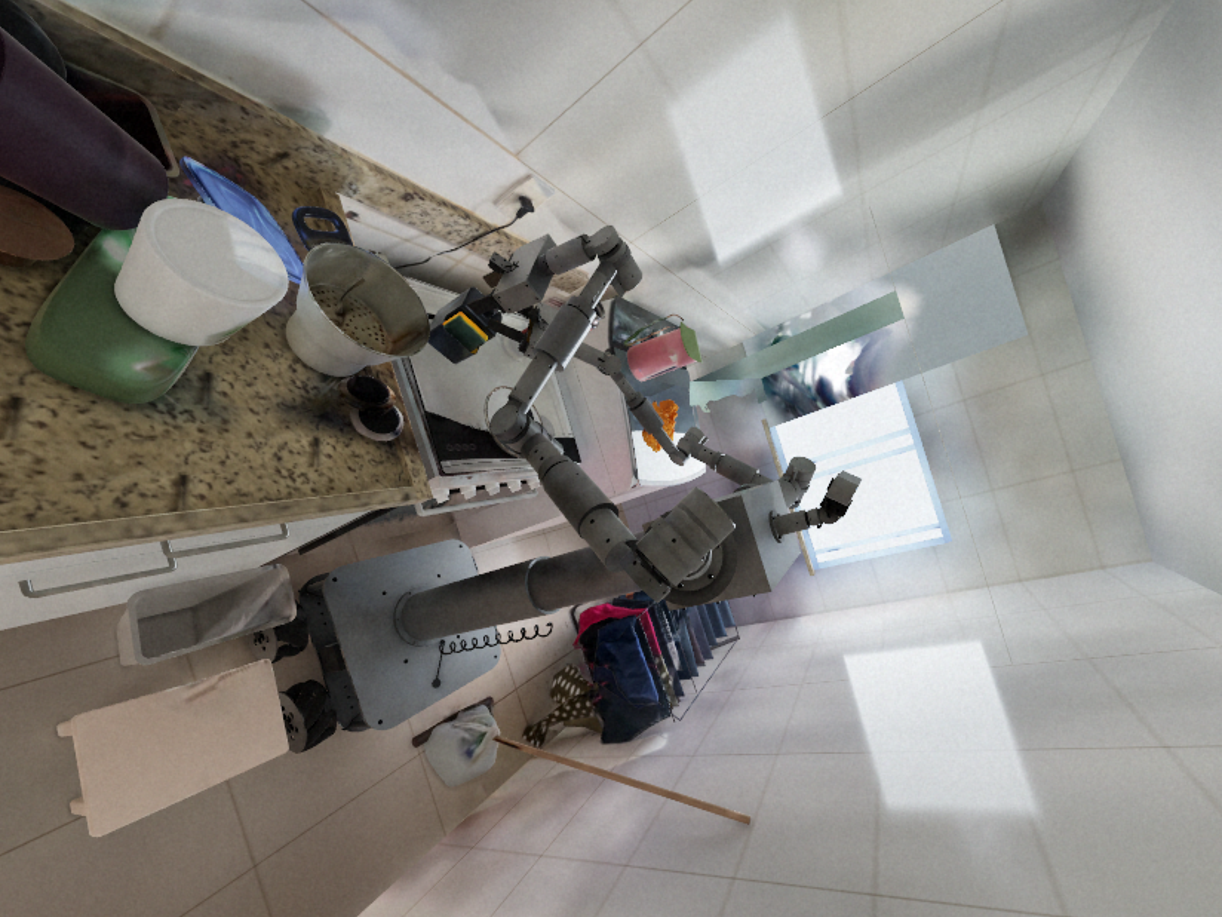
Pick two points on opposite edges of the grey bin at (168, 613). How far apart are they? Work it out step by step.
True size ≈ 14.5 cm
Opposite edges: (197, 578), (210, 645)
Size in pixels = sqrt((210 - 197)^2 + (645 - 578)^2) = 68 px
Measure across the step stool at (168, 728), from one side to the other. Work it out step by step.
True size ≈ 22.7 cm
Opposite edges: (157, 691), (189, 796)
Size in pixels = sqrt((189 - 157)^2 + (796 - 691)^2) = 110 px
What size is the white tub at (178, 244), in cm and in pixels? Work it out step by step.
True size ≈ 17.4 cm
Opposite edges: (178, 342), (229, 215)
Size in pixels = sqrt((229 - 178)^2 + (342 - 215)^2) = 137 px
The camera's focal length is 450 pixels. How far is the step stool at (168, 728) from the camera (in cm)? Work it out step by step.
Distance from the camera = focal length * true size / size in pixels = 450 * 22.7 / 110 = 92.9 cm
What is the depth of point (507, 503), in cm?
182.1
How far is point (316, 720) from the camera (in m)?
1.29
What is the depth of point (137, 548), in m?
0.64
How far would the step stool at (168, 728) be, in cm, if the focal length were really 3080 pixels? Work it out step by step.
Distance from the camera = focal length * true size / size in pixels = 3080 * 22.7 / 110 = 635.6 cm
